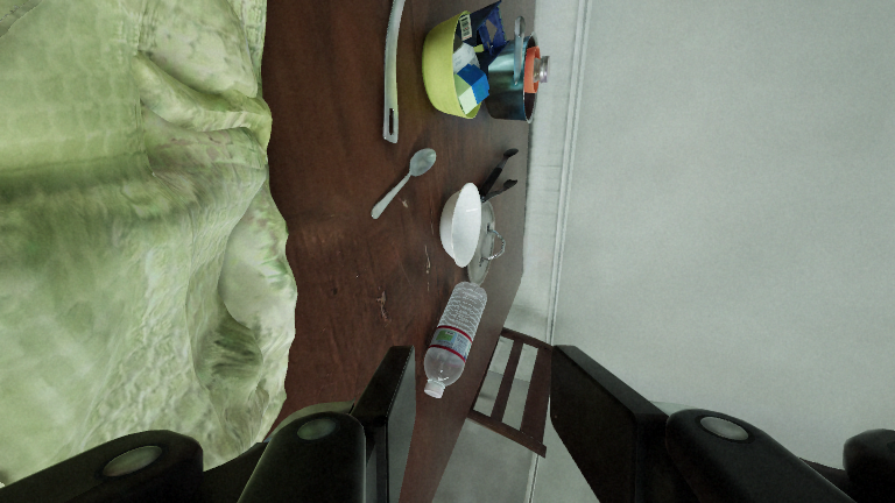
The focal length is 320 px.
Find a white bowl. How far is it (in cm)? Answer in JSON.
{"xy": [458, 206], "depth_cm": 54.7}
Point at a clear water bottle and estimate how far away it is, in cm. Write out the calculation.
Location: (463, 318)
Opposite edges: (436, 383), (474, 283)
Apparent size = √((474 - 436)² + (383 - 283)²) = 107 px
Physical size ≈ 17.9 cm
Distance = focal length · physical size / apparent size = 320 · 17.9 / 107 = 53.5 cm
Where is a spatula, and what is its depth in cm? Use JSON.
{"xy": [395, 11], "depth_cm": 31.6}
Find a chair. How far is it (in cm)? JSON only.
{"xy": [530, 434], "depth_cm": 98.1}
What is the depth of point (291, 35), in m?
0.23
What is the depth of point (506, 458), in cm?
125.5
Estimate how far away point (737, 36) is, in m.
0.80
